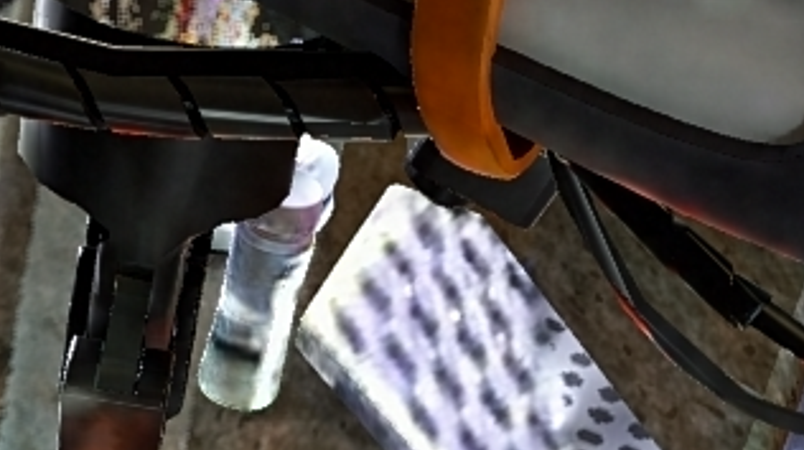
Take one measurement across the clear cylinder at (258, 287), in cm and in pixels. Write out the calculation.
Real size ≈ 4.3 cm
Edges: (223, 279), (297, 297)
Size in pixels = √((297 - 223)² + (297 - 279)²) = 76 px
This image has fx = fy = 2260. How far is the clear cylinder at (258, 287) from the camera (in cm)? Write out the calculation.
Depth = focal length · real size / size in pixels = 2260 · 4.3 / 76 = 127.9 cm
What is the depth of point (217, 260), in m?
1.426
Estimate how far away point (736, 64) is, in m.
0.324
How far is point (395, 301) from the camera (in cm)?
138.9
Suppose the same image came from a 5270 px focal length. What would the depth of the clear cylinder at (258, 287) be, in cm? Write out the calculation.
Depth = focal length · real size / size in pixels = 5270 · 4.3 / 76 = 298.2 cm
